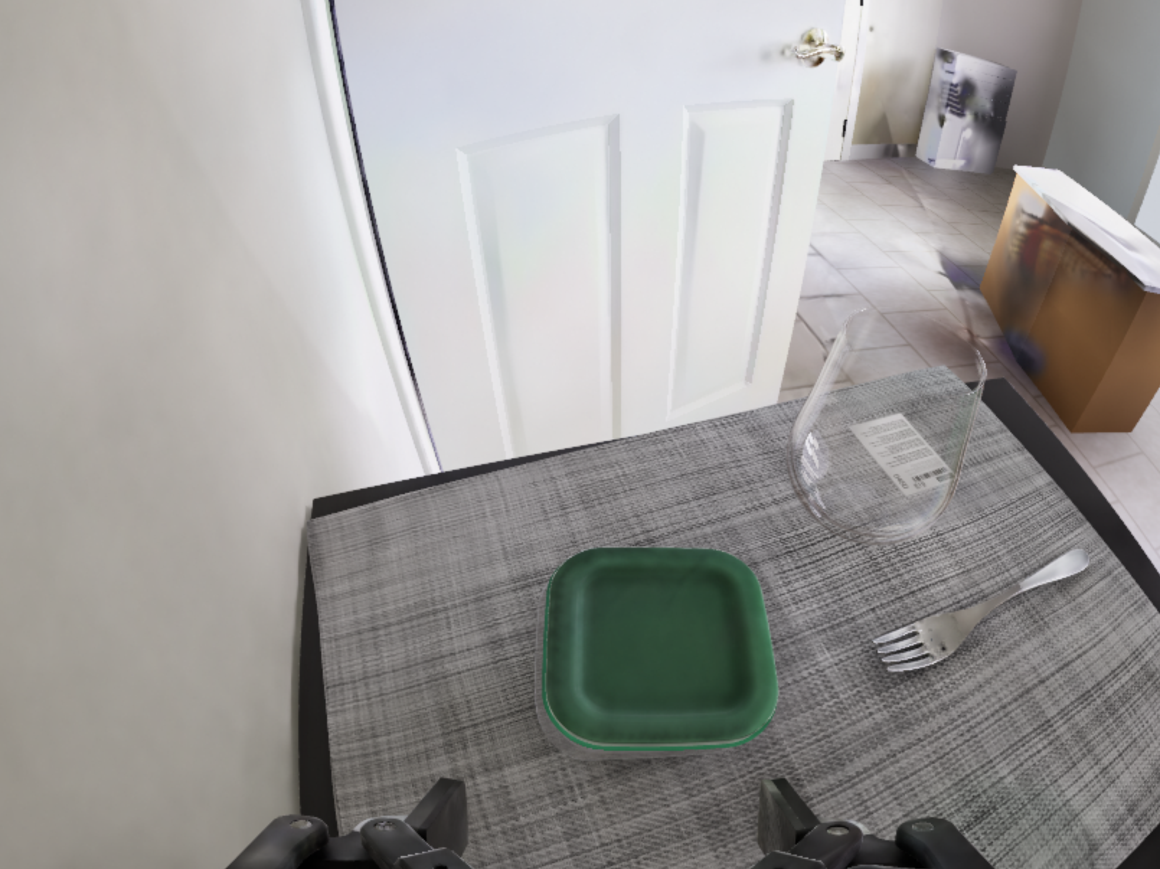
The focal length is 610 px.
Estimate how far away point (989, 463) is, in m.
0.341
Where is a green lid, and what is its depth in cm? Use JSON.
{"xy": [611, 643], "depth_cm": 22.7}
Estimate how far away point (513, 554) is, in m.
0.303
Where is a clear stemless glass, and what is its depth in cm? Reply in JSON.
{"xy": [894, 405], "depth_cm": 22.4}
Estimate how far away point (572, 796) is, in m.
0.224
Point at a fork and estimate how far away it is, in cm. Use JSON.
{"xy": [944, 630], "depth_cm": 26.3}
